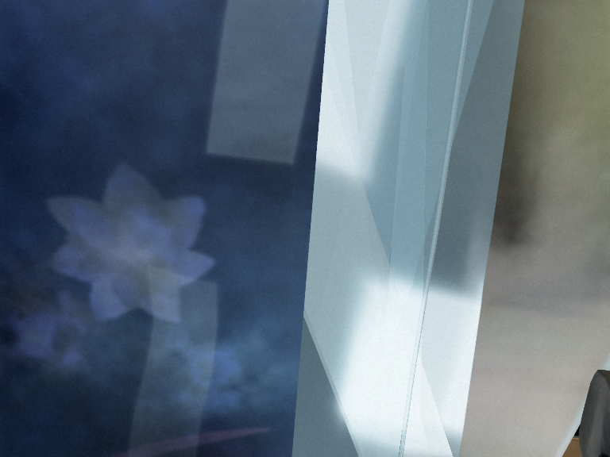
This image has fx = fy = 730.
**Question:** depth check: point (x=238, y=24) vs point (x=137, y=377), which is farther
**Answer:** point (x=137, y=377)

**Question:** Please identify which of point (x=166, y=451) and point (x=489, y=383) is nearest the camera.
**Answer:** point (x=166, y=451)

**Question:** How distant is point (x=238, y=24) from point (x=137, y=377), in inches? Roughly is fine.
**Answer:** 2 inches

